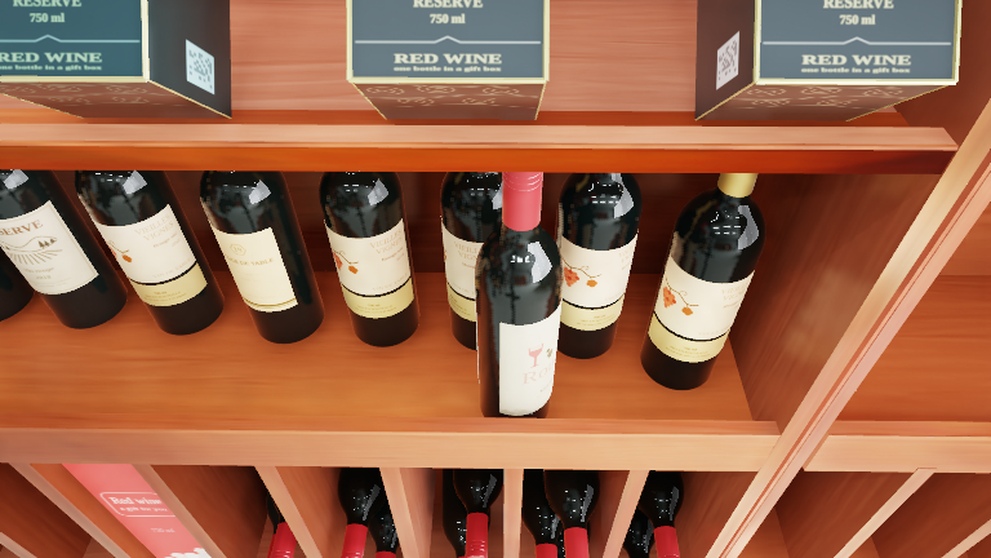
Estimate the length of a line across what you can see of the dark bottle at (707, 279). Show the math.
True size: about 7.2 cm
Edge pixels: (663, 267), (746, 290)
Size in the image = sqrt((746 - 663)^2 + (290 - 267)^2) = 86 px
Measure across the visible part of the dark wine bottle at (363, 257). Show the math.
True size: about 7.2 cm
Edge pixels: (335, 262), (411, 251)
Size in the image = sqrt((411 - 335)^2 + (262 - 251)^2) = 77 px
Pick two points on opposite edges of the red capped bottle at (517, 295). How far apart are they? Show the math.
True size: about 6.8 cm
Edge pixels: (474, 295), (562, 295)
Size in the image = 562 - 474 = 88 px
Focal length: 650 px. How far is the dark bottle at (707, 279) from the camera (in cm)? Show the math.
Depth = focal length * true size / size in the image = 650 * 7.2 / 86 = 54.4 cm
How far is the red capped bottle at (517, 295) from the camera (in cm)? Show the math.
Depth = focal length * true size / size in the image = 650 * 6.8 / 88 = 50.2 cm
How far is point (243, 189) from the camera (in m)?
0.552
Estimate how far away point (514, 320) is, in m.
0.496
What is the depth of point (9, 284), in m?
0.706
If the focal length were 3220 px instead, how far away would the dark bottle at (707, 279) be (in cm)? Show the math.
Depth = focal length * true size / size in the image = 3220 * 7.2 / 86 = 269.6 cm
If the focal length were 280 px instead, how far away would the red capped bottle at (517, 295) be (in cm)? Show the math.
Depth = focal length * true size / size in the image = 280 * 6.8 / 88 = 21.6 cm
